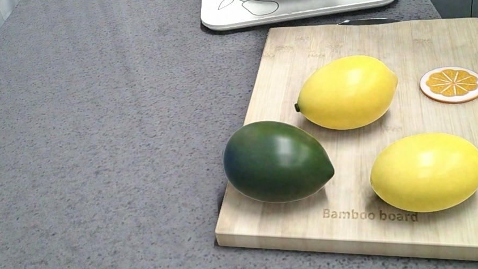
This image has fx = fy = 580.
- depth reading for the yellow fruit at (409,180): 0.40 m
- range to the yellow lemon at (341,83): 0.49 m
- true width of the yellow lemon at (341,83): 0.07 m
